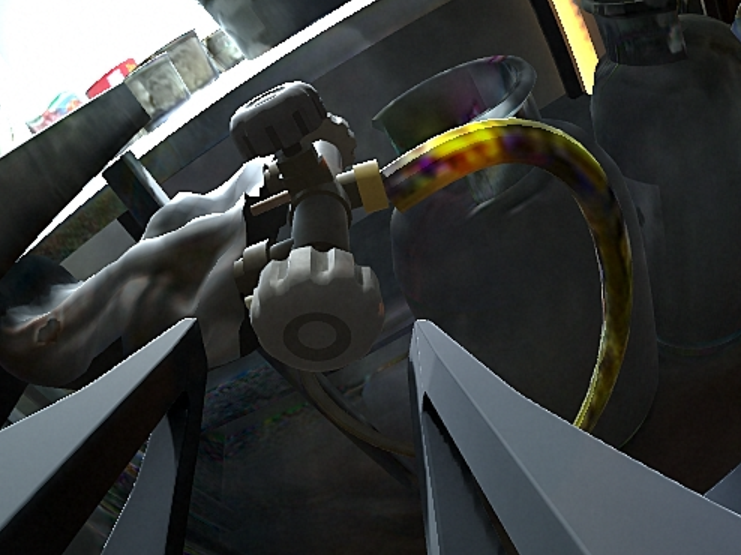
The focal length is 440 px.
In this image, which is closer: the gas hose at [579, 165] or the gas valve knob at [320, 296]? the gas valve knob
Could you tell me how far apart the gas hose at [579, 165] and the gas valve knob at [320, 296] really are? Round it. 10 cm
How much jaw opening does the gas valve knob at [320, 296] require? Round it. 3 cm
